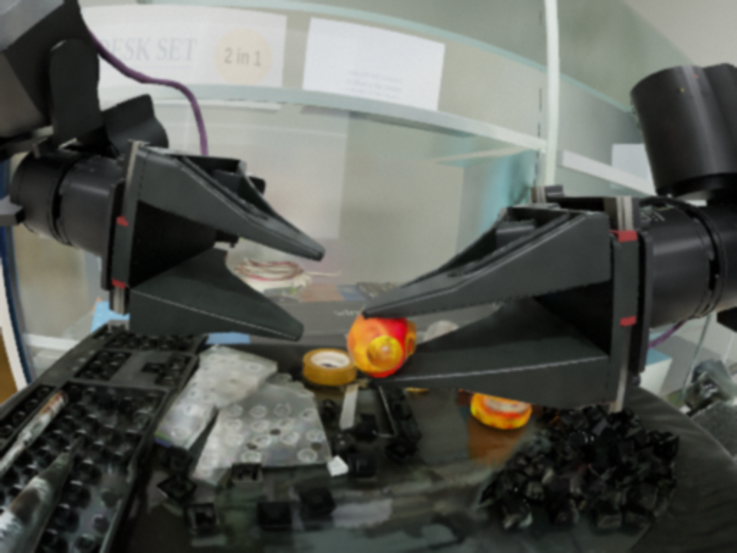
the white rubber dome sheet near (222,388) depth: 0.267 metres.
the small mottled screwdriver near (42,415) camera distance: 0.160 metres.
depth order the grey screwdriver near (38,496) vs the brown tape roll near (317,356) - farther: The brown tape roll.
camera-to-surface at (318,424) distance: 0.247 metres.
